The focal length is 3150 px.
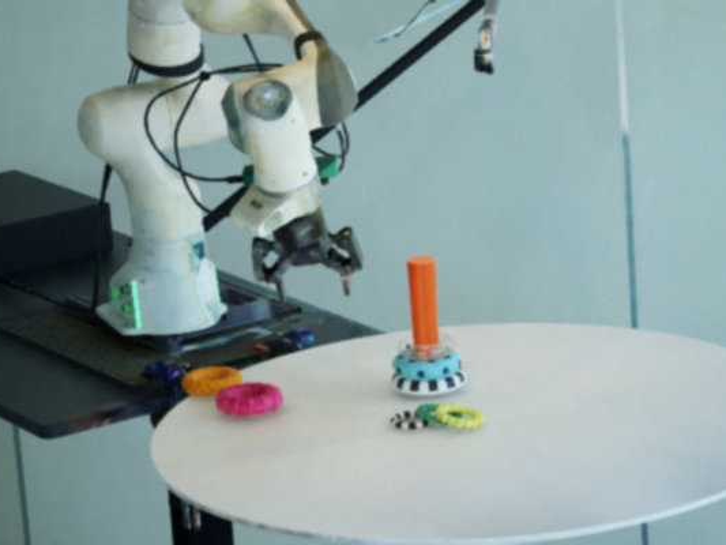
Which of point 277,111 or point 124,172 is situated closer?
point 277,111

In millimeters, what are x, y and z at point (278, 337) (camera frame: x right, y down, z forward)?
(-133, 102, 4947)

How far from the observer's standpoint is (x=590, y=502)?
404.2 cm

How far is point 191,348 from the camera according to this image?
16.141 ft

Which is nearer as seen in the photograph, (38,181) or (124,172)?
(124,172)

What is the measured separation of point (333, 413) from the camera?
4453mm

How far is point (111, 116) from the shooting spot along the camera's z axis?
4780 mm

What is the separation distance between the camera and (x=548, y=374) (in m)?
4.560

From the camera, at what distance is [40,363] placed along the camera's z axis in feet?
16.196

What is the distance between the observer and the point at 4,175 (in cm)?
578.0

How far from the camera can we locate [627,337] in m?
4.704

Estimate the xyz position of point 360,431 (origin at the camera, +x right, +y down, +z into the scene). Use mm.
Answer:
(-4, 220, 4371)

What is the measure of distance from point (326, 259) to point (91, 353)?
27.26 inches

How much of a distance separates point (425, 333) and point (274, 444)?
0.987ft

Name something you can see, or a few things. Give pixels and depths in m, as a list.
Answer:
- yellow green ring (477, 418): 4.349 m
- clear transparent ring (405, 342): 4.504 m
- orange ring (215, 376): 4.614 m
- pink ring (252, 401): 4.452 m
- orange upright post (421, 319): 4.487 m

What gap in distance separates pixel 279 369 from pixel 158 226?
34.4 cm

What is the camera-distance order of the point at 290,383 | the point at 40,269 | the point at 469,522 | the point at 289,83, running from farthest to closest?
1. the point at 40,269
2. the point at 290,383
3. the point at 289,83
4. the point at 469,522

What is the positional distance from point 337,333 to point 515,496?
96.3 cm
